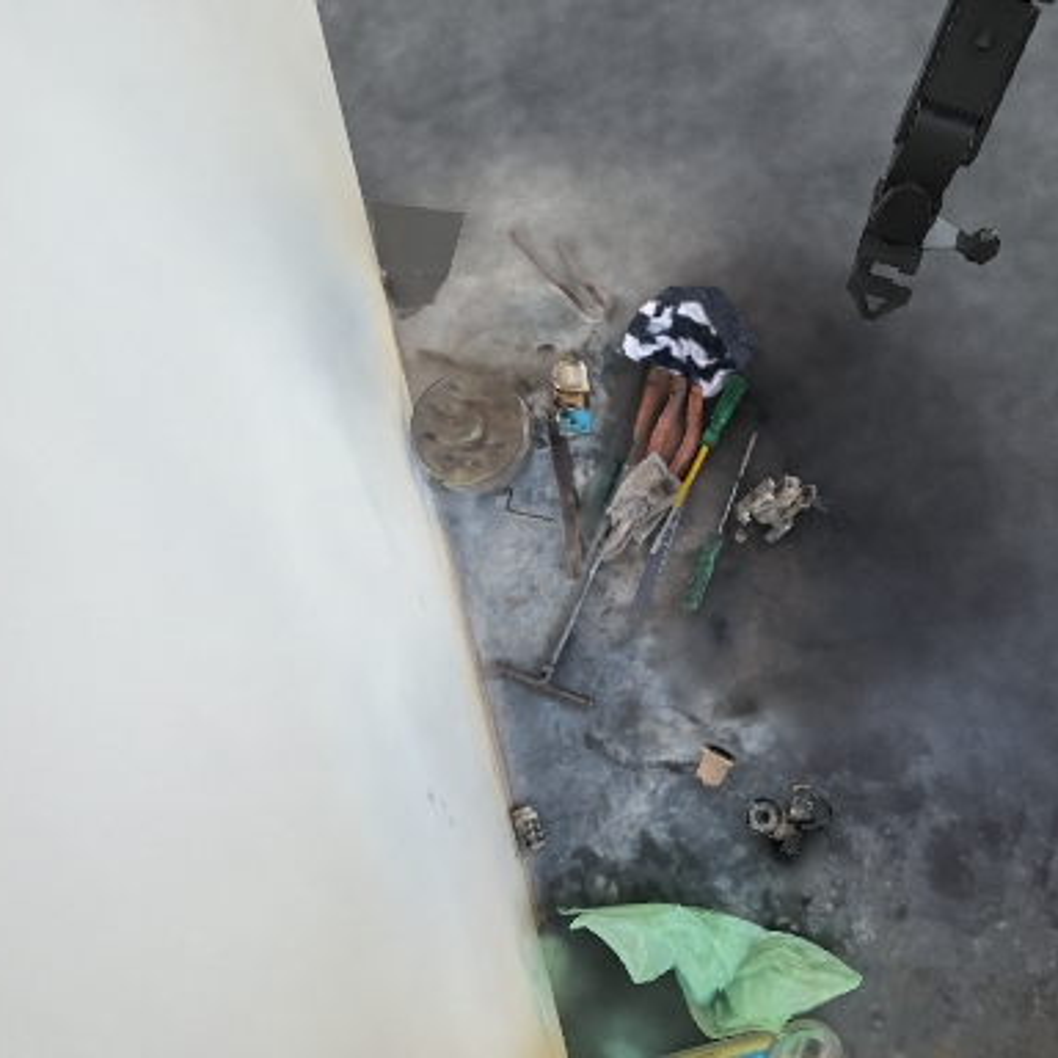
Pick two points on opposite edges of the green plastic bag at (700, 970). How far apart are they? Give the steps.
Real span ≈ 10.5 cm
Endpoints: (688, 1008), (719, 912)
Span in the image = √((719 - 688)² + (1008 - 912)²) = 101 px
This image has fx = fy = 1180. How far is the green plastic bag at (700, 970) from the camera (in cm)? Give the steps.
Depth = focal length × real span / span in the image = 1180 × 10.5 / 101 = 122.7 cm
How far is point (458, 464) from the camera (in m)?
1.502
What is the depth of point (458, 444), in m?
1.507
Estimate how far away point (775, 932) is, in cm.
131.5
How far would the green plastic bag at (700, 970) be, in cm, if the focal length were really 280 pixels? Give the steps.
Depth = focal length × real span / span in the image = 280 × 10.5 / 101 = 29.1 cm
